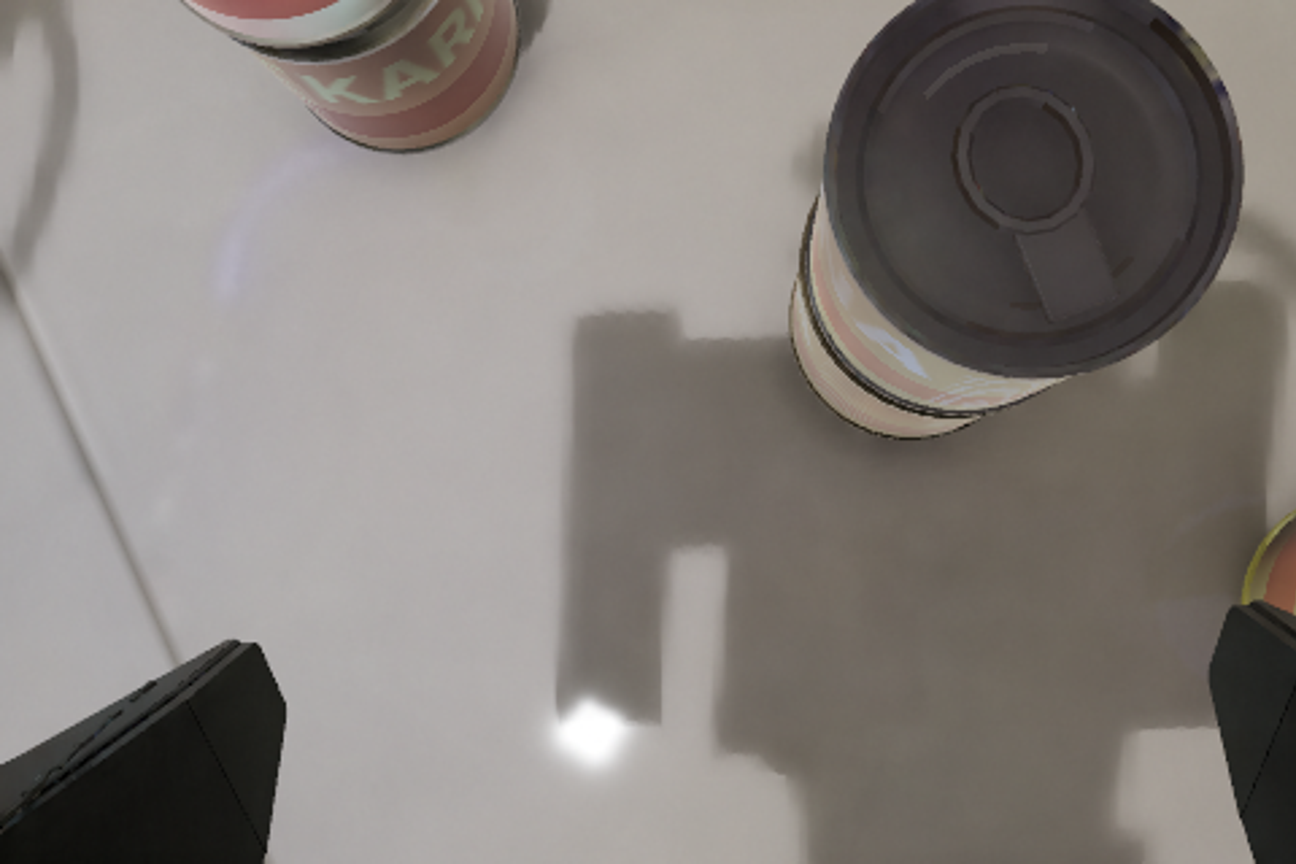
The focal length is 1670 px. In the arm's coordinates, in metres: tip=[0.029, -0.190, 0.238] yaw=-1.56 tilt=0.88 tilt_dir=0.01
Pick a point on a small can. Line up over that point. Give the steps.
Small can: at (827, 382)
Spot straight below the gripper: (740, 550)
Error right in the image ≈ 0.018 m
Error up in the image ≈ 0.034 m
Image right, in the arm's axes = (cos(yaw), sin(yaw)) = (cos(-1.56), sin(-1.56)) = (0.011, -1.000)
Image up, in the arm's axes = (-sin(yaw), cos(yaw)) = (1.000, 0.011)
Move = error right × image right + error up × image up = 0.018 × (0.011, -1.000) + 0.034 × (1.000, 0.011) = (0.034, -0.018) m
Goal = tip + move = (0.029, -0.190) + (0.034, -0.018) = (0.063, -0.208) m
Length of the move = √(0.034² + (-0.018)²) = 0.038 m
Lined up before moving (within 0.02 m)? 0.038 ≥ 0.02, so no
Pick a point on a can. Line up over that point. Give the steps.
Can: at (986, 233)
Spot straight below the gripper: (740, 550)
Error right in the image ≈ 0.034 m
Error up in the image ≈ 0.044 m
Image right, in the arm's axes = (cos(yaw), sin(yaw)) = (cos(-1.56), sin(-1.56)) = (0.011, -1.000)
Image up, in the arm's axes = (-sin(yaw), cos(yaw)) = (1.000, 0.011)
Move = error right × image right + error up × image up = 0.034 × (0.011, -1.000) + 0.044 × (1.000, 0.011) = (0.044, -0.034) m
Goal = tip + move = (0.029, -0.190) + (0.044, -0.034) = (0.073, -0.224) m
Length of the move = √(0.044² + (-0.034)²) = 0.056 m
Lined up before moving (within 0.02 m)? 0.056 ≥ 0.02, so no
